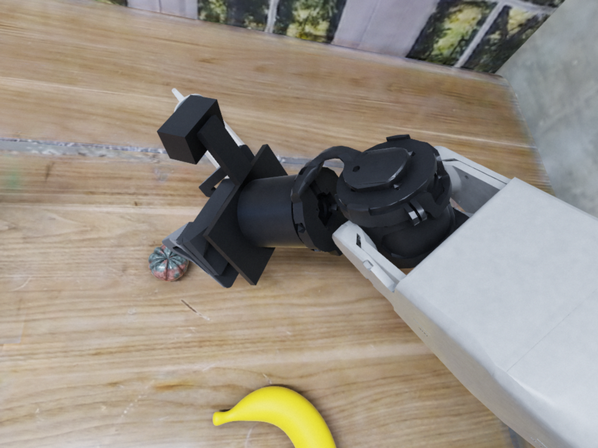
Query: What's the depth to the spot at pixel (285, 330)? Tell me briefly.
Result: 0.427 m or so.
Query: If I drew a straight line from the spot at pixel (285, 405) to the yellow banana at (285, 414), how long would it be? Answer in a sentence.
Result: The distance is about 0.008 m.
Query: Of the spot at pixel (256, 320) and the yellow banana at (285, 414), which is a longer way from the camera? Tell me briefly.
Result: Farther: the spot at pixel (256, 320)
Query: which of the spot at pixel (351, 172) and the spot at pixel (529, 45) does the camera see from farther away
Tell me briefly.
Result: The spot at pixel (529, 45), by depth.
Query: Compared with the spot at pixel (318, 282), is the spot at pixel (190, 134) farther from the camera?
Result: no
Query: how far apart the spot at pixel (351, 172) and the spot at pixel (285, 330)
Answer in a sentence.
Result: That's roughly 0.255 m.
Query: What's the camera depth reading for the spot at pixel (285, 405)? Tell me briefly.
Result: Looks like 0.361 m.
